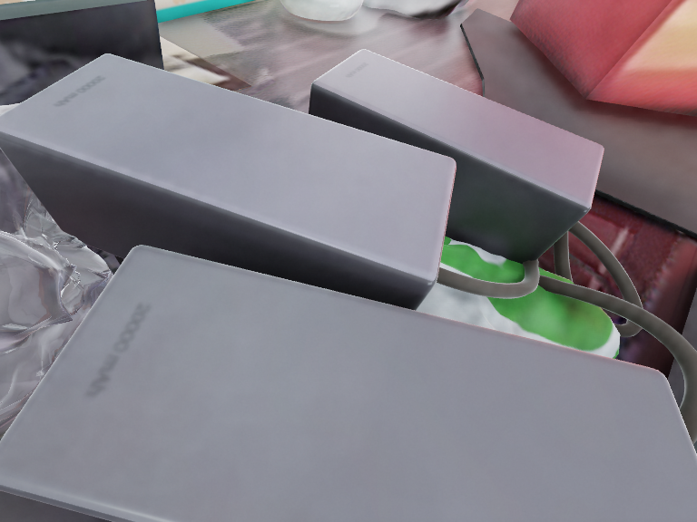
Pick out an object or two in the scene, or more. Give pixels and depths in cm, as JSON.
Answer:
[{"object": "grey power bank", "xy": [137, 176], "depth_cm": 8.4}]

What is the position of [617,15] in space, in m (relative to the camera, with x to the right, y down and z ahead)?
(0.180, -0.167, 0.255)

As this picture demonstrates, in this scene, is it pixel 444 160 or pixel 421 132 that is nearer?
pixel 444 160

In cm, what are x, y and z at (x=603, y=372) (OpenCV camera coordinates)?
(5.5, 2.5, 8.2)

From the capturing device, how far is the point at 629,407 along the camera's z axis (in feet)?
0.258

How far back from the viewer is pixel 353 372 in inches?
2.78

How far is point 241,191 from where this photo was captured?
8.7 cm

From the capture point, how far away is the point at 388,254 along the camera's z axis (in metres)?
0.084

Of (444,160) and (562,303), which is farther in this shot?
(562,303)

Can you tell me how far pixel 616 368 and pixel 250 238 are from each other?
90 millimetres

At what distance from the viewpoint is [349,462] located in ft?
0.200

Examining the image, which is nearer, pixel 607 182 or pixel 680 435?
pixel 680 435

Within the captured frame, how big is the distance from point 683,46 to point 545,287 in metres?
0.216

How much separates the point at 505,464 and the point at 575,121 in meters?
0.290

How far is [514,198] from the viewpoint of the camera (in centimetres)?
15.0

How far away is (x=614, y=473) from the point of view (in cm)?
7.0

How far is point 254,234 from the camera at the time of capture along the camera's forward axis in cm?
8.6
